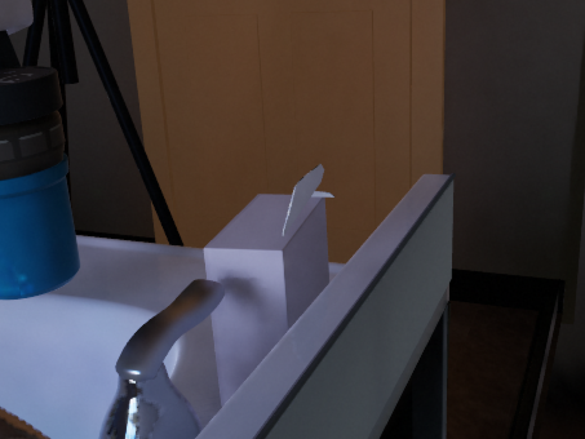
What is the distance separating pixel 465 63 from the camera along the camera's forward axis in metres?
2.045

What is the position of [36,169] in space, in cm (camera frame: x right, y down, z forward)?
(-14.0, -2.7, 41.9)

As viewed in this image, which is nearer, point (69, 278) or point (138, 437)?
point (138, 437)

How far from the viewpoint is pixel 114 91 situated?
1.112 metres

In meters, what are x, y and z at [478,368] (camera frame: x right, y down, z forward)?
(0.452, 0.364, 1.893)

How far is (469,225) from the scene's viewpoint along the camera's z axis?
218.2cm

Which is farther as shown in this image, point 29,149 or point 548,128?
point 548,128

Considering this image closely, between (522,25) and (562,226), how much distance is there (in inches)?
21.26

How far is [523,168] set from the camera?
2.075m

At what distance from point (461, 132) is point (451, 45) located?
0.760 feet

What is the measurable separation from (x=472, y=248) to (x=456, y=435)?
69.6 centimetres

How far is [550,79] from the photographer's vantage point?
1979mm

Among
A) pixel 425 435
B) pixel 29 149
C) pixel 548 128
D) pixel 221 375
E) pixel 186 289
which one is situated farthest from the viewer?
pixel 548 128

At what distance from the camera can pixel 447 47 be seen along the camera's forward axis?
2.049 m

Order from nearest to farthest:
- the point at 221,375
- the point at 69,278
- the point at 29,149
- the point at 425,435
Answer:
the point at 221,375 → the point at 29,149 → the point at 69,278 → the point at 425,435

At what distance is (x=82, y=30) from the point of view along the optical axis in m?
1.090

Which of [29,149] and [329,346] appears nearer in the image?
[329,346]

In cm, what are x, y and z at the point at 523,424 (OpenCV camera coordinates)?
(45.0, 39.9, 151.4)

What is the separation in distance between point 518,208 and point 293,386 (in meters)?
1.956

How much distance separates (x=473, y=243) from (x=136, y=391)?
1997 mm

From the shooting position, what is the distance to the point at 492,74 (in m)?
2.028

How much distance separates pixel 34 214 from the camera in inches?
16.70

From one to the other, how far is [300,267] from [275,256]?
1.20 inches
